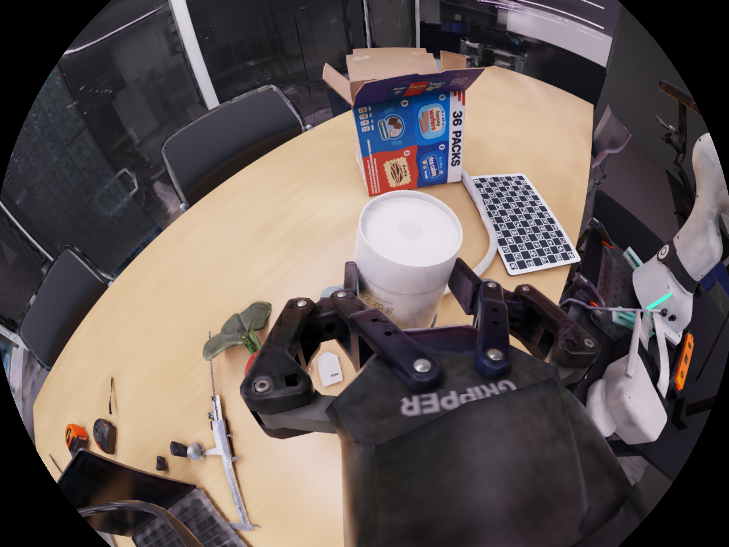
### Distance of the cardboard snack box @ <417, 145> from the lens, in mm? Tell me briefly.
481 millimeters, roughly.

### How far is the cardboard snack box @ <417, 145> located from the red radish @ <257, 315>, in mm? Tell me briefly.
Close to 454 millimeters.

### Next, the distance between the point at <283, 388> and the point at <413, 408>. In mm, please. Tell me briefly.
I get 39 millimeters.

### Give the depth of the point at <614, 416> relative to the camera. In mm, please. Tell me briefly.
Its depth is about 232 millimeters.

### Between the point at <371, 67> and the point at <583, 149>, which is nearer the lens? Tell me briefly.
The point at <371, 67> sits closer.

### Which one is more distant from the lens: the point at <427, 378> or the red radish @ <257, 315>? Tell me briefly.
The red radish @ <257, 315> is the more distant one.

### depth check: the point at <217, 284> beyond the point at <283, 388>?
yes

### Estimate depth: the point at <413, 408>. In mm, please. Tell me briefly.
Around 65 millimeters.

